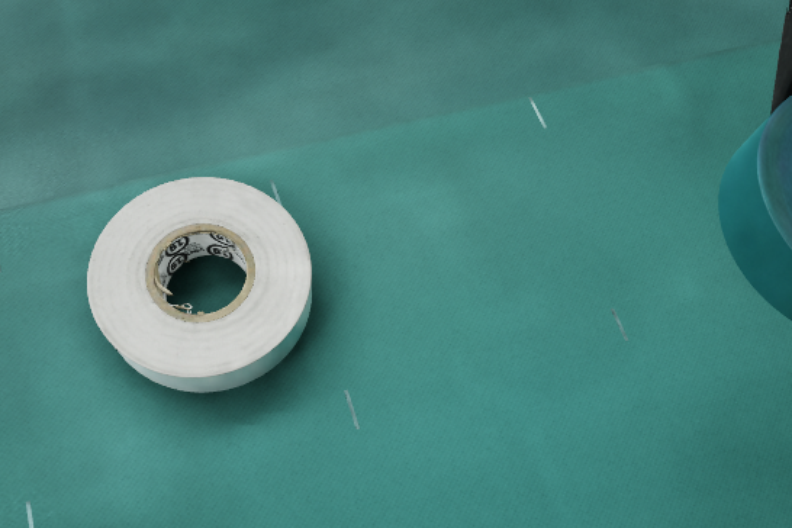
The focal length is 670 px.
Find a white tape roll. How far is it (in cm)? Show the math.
Pixel: (232, 211)
Opposite edges: (126, 205), (281, 360)
Size in pixels = sqrt((281 - 126)^2 + (360 - 205)^2) = 219 px
Actual size: about 7.8 cm
Depth = focal length * actual size / size in pixels = 670 * 7.8 / 219 = 23.9 cm
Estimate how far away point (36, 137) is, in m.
0.29
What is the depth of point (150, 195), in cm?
24.2
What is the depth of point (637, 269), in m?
0.27
